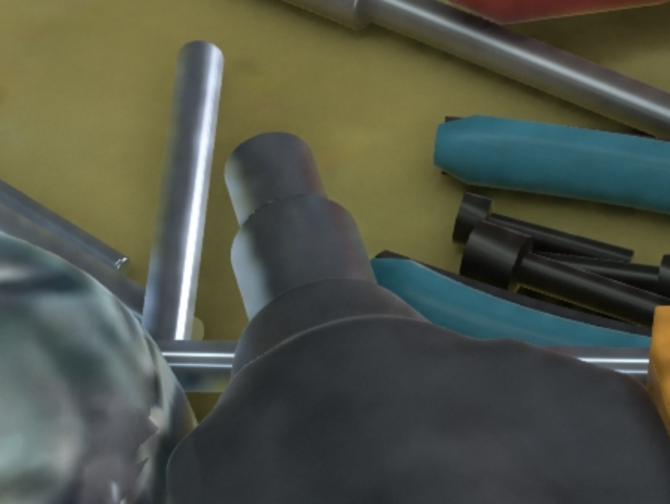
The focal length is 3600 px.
The camera is separated from the blue pliers at pixel <660, 167> by 62.4 cm.
The camera is separated from the spot at pixel <398, 430> by 50.6 cm.
The camera is separated from the spot at pixel <40, 485> by 53.8 cm.
The camera is separated from the spot at pixel <55, 367> by 55.3 cm.
The camera is separated from the spot at pixel <285, 451> by 50.8 cm.
The camera is separated from the spot at pixel <215, 164> by 64.2 cm.
Seen from the camera, the spot at pixel <298, 219> lies at a depth of 56.5 cm.
The real-world distance between the spot at pixel <298, 219> and the blue pliers at pixel <660, 167> is approximately 8.6 cm.
